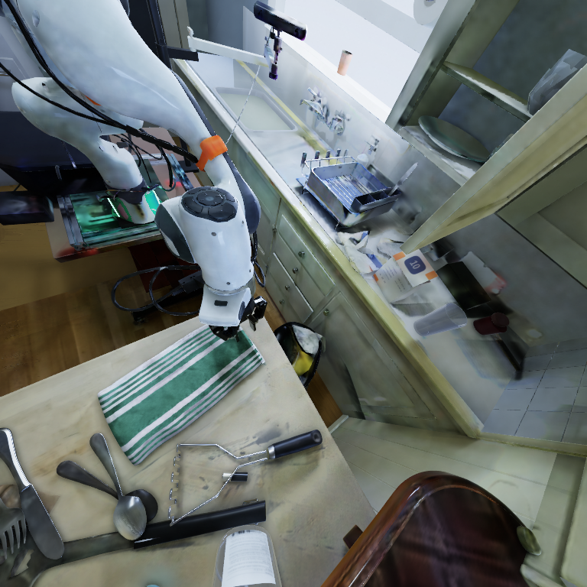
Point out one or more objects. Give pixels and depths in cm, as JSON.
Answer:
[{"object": "cupboard door", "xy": [423, 411], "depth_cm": 70.7}, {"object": "spoon", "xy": [132, 514], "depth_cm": 33.1}, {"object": "kitchen drawer", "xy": [307, 254], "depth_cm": 93.6}, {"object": "plate", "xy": [458, 147], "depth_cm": 66.3}, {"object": "long black handled utensil", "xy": [79, 546], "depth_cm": 31.8}, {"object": "potato masher", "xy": [301, 439], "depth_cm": 44.0}]

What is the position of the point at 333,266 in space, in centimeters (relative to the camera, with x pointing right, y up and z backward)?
(16.9, 11.4, -81.5)

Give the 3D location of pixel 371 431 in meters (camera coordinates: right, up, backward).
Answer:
(0.382, -0.673, -0.944)

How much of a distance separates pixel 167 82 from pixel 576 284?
121.8 cm

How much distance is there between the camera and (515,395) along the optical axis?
0.625 metres

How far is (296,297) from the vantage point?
3.970 ft

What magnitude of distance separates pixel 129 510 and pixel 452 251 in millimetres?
1300

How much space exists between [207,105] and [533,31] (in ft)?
4.729

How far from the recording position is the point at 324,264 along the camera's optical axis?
2.827 feet

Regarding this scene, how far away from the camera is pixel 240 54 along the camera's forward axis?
781mm

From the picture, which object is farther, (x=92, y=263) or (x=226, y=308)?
(x=92, y=263)

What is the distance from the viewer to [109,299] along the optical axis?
1319 mm

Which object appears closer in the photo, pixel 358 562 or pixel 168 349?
pixel 358 562

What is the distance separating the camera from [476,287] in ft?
2.643

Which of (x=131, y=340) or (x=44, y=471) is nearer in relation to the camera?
(x=44, y=471)

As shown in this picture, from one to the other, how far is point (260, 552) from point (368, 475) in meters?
0.564

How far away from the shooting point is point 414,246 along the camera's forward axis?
0.347 m

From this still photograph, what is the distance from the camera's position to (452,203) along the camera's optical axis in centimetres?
28.0
